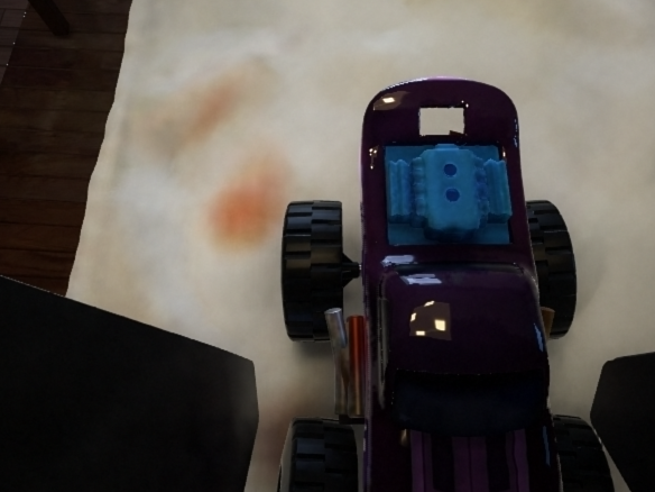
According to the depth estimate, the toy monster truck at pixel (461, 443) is 6.2 centimetres from the camera.
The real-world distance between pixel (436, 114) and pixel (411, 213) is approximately 6.4 centimetres.
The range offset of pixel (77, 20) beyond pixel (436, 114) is 116.8 centimetres.
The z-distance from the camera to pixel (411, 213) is 7.2 centimetres.
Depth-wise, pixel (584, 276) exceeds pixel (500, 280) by 4.8 centimetres.
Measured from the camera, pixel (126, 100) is 13.1 centimetres away.
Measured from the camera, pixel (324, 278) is 8.7 centimetres away.
